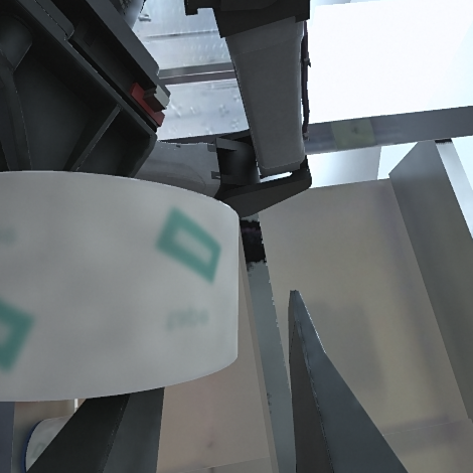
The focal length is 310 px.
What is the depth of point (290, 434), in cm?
44.4
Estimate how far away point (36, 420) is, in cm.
48.4
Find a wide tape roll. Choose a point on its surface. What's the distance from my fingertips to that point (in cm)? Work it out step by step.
Where the fingertips would meet: pixel (229, 313), depth: about 12.1 cm
Wide tape roll: pixel (28, 254), depth: about 6.9 cm
Forward = object depth - fingertip depth = 6.9 - 12.1 = -5.2 cm
Right of the fingertips: about -4.3 cm
Down from the fingertips: about -2.5 cm
Straight-line distance = sqrt(forward^2 + right^2 + down^2) = sqrt((-5.2)^2 + (-4.3)^2 + (-2.5)^2) = 7.2 cm
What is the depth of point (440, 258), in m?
0.629
